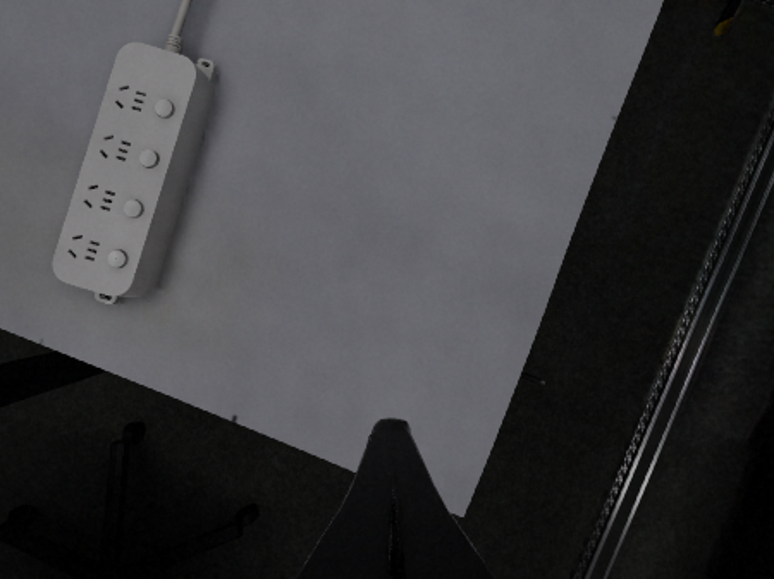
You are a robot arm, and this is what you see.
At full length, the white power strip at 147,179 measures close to 8.9 inches.
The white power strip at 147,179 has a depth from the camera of 11.6 inches.
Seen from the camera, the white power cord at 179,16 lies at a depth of 12.0 inches.
